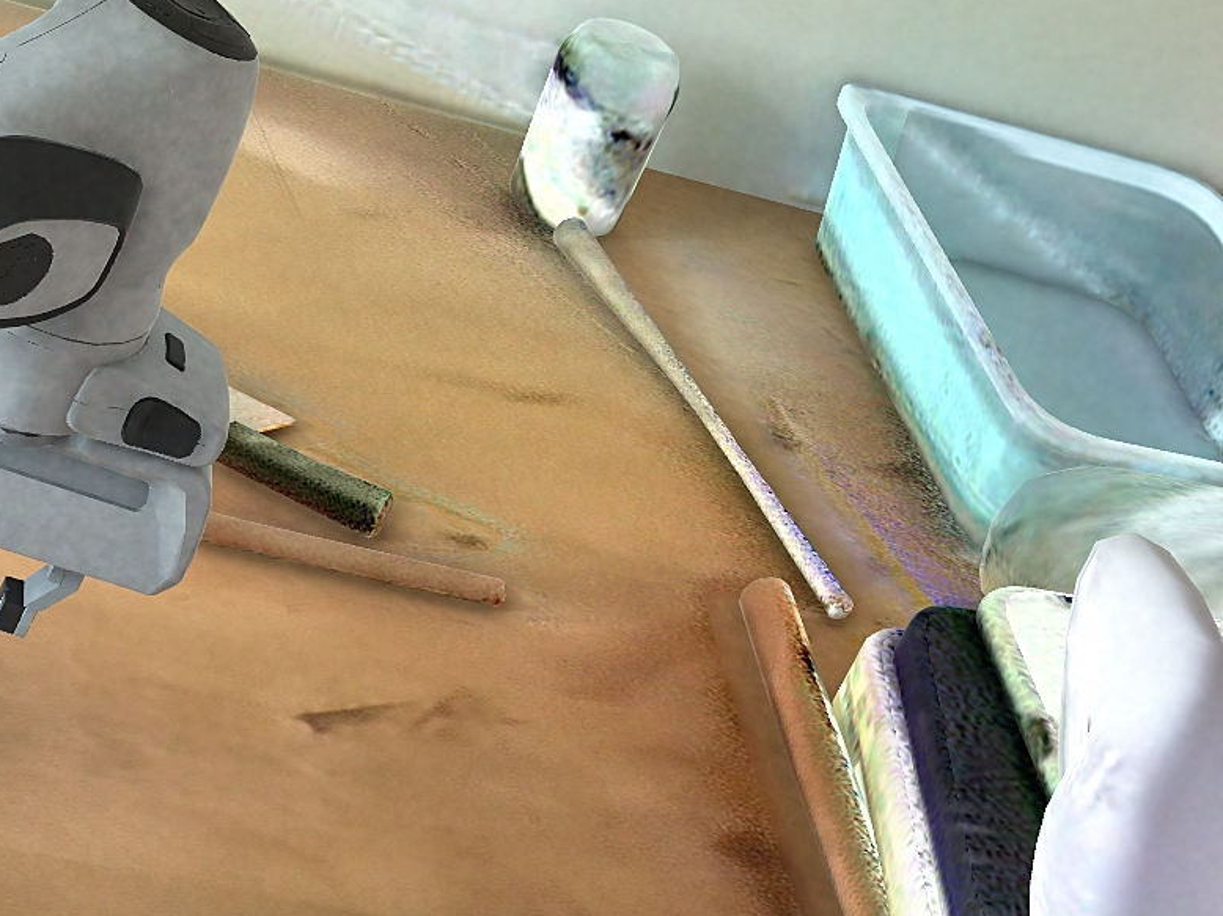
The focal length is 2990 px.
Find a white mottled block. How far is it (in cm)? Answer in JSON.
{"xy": [632, 76], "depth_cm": 185.2}
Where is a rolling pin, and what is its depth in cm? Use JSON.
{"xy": [852, 871], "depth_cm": 144.1}
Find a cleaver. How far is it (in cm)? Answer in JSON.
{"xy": [359, 497], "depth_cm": 156.6}
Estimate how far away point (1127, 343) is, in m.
2.04
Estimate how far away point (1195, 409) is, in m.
1.99
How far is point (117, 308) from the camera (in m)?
1.13
